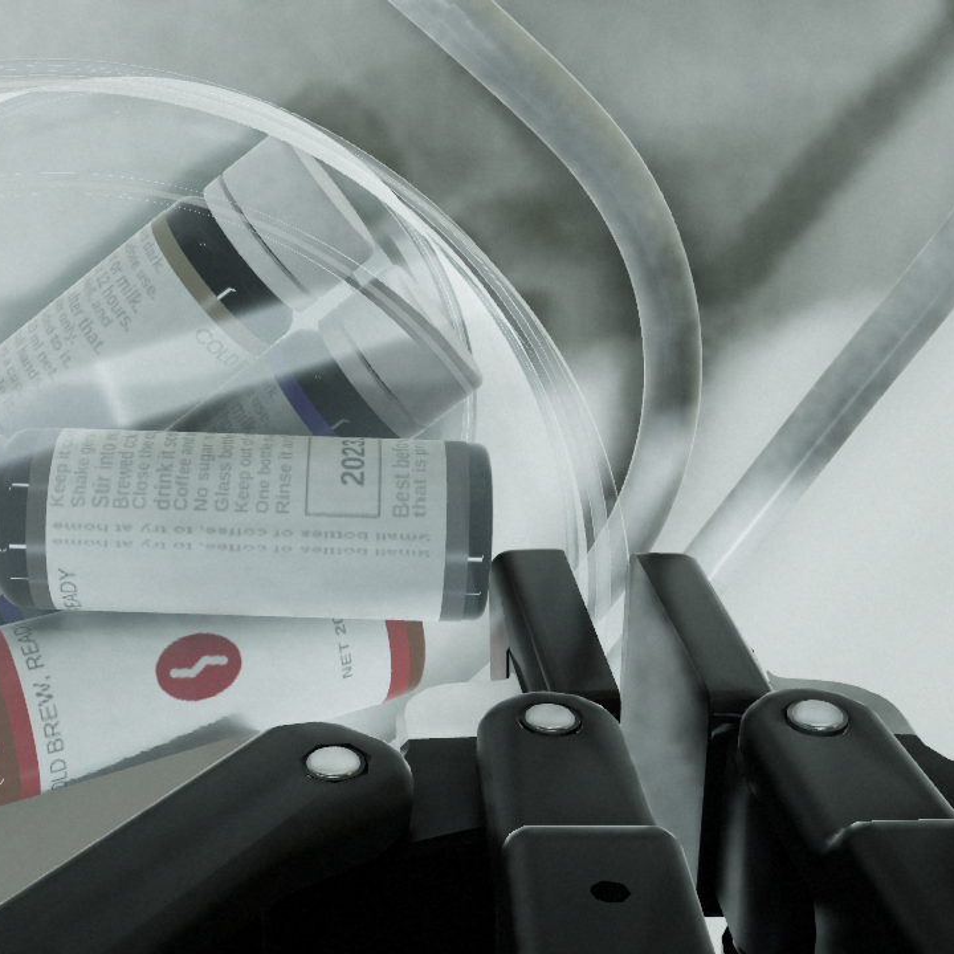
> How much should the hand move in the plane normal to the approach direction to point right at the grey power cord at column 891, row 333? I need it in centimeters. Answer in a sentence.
Move the gripper 4.3 centimetres to the right and 2.5 centimetres up.
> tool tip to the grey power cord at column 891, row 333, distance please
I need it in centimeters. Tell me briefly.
approx 6.1 centimetres
